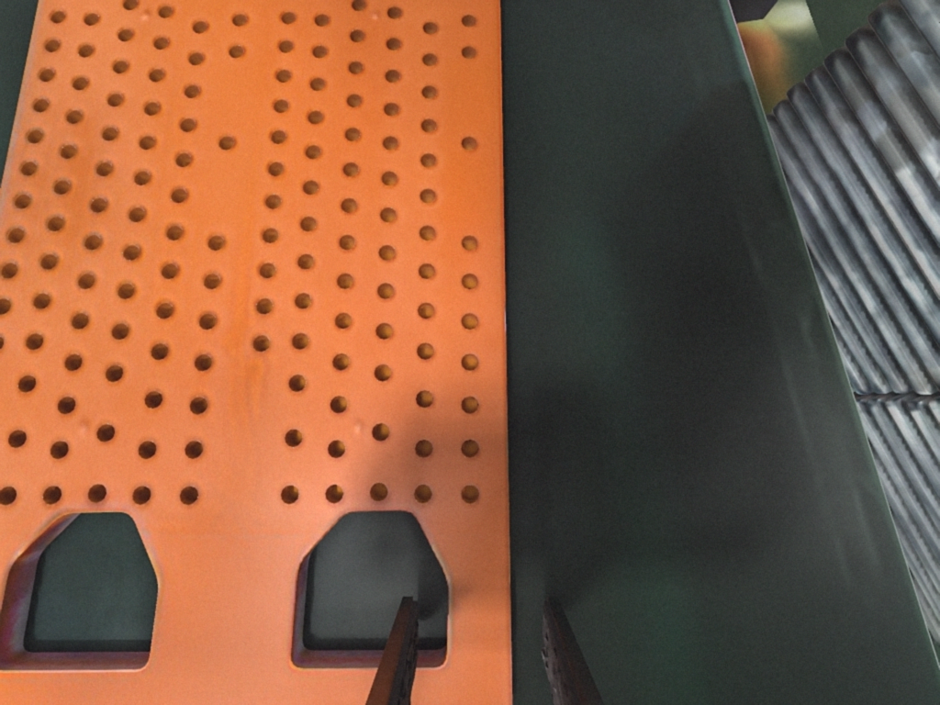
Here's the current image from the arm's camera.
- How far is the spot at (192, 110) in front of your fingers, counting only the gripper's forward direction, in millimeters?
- ~32 millimeters
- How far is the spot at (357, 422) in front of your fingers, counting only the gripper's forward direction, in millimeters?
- ~13 millimeters
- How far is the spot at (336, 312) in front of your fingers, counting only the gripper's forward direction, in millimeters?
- ~19 millimeters
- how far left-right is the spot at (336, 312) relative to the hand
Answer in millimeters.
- 65 millimeters left
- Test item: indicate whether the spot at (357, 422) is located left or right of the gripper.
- Left
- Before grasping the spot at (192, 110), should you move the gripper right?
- Nope
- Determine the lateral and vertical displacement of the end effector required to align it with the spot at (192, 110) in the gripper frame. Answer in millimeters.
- 142 millimeters left and 229 millimeters up
